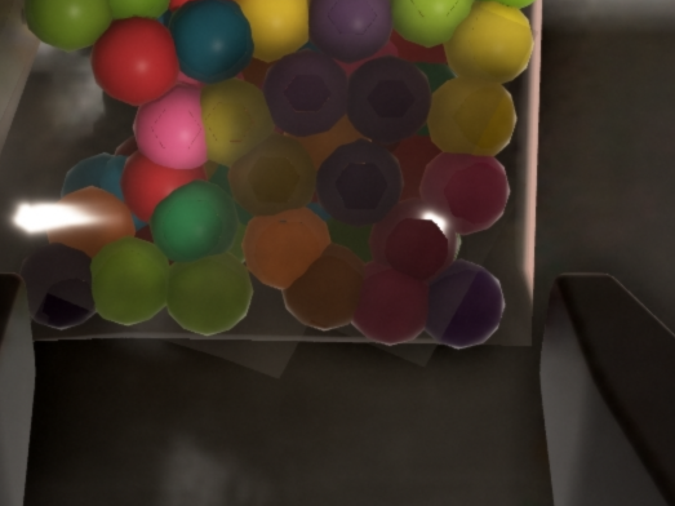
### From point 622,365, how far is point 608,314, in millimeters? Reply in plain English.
Around 7 millimeters.

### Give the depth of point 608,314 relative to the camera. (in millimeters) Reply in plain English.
Maybe 103 millimeters.

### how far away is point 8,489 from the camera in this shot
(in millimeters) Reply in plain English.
Its depth is about 102 millimeters.

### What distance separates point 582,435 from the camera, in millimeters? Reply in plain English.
It's 100 millimeters away.

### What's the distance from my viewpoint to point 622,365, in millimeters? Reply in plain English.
It's 97 millimeters away.

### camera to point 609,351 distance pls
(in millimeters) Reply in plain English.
99 millimeters or so.

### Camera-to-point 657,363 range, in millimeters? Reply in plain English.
97 millimeters from the camera.

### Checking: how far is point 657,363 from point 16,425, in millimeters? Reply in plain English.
44 millimeters

